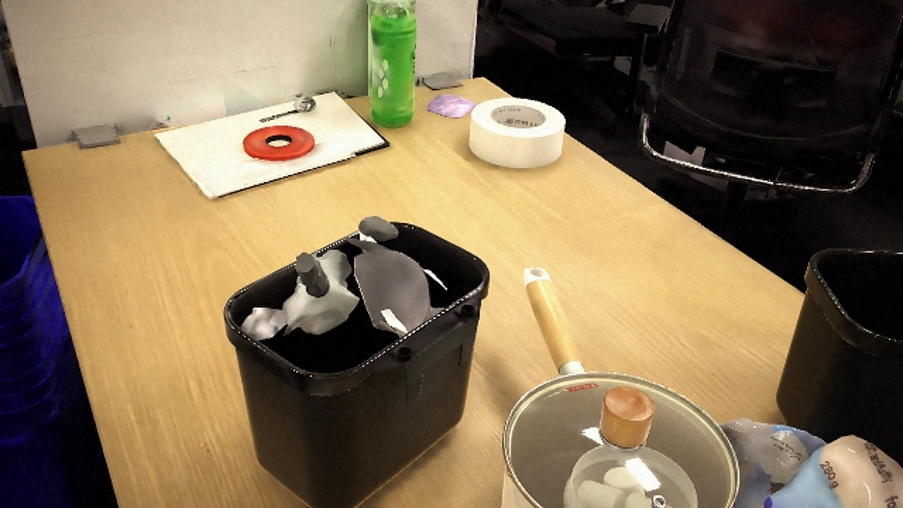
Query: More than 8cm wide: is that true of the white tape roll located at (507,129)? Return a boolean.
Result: true
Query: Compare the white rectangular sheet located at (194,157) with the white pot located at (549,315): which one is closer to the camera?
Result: the white pot
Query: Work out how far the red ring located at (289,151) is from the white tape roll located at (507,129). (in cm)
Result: 30.0cm
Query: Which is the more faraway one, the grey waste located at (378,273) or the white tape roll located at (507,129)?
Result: the white tape roll
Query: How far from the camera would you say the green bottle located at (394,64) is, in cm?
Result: 117.2cm
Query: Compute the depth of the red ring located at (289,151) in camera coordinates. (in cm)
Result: 111.8cm
